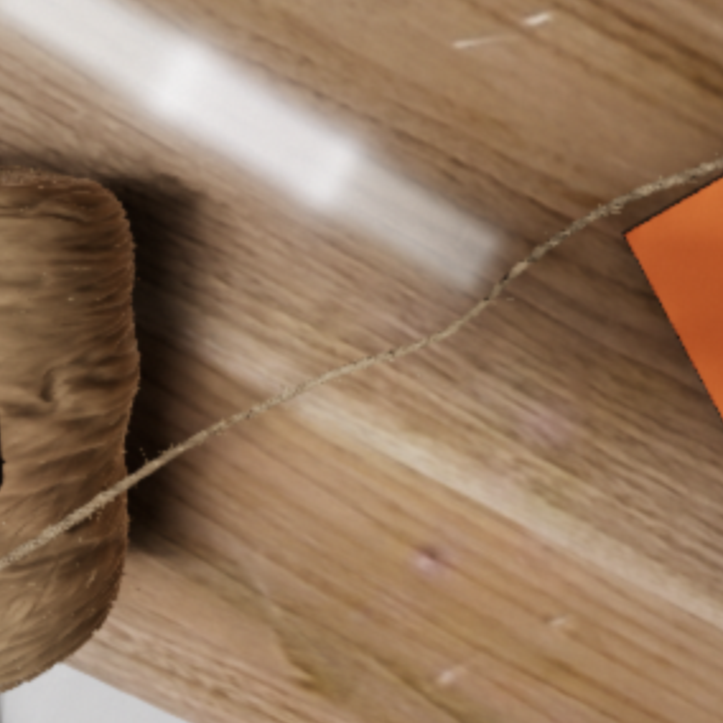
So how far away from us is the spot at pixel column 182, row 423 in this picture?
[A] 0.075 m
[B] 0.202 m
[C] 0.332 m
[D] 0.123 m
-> B
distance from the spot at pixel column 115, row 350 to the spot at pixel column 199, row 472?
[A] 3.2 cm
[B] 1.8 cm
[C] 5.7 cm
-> C
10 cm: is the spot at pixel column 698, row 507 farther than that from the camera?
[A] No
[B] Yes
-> B
